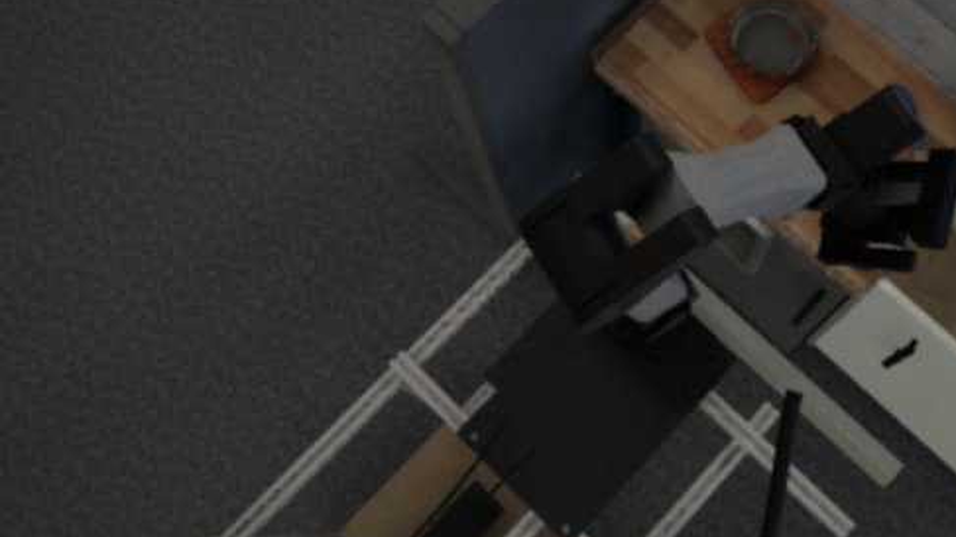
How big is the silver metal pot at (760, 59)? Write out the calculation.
Actual span ~ 9.9 cm
Edge pixels: (735, 10), (804, 62)
Span in pixels = sqrt((804 - 735)**2 + (62 - 10)**2) = 86 px
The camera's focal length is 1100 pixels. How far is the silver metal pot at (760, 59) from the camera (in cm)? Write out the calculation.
Distance from the camera = focal length * actual span / span in pixels = 1100 * 9.9 / 86 = 126.6 cm
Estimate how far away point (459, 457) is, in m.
1.62
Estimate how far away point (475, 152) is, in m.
1.38
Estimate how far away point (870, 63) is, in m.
1.27
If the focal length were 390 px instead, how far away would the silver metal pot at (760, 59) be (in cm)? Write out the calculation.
Distance from the camera = focal length * actual span / span in pixels = 390 * 9.9 / 86 = 44.9 cm
